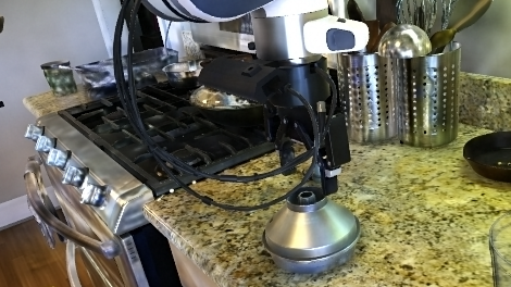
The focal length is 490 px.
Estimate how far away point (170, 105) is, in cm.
131.3
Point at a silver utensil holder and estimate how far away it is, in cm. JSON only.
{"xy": [450, 72], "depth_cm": 88.3}
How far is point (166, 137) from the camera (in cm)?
111.7
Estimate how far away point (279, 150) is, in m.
0.67
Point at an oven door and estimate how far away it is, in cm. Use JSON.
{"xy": [122, 270], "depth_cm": 101.3}
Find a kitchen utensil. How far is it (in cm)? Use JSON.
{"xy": [436, 40], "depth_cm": 84.5}
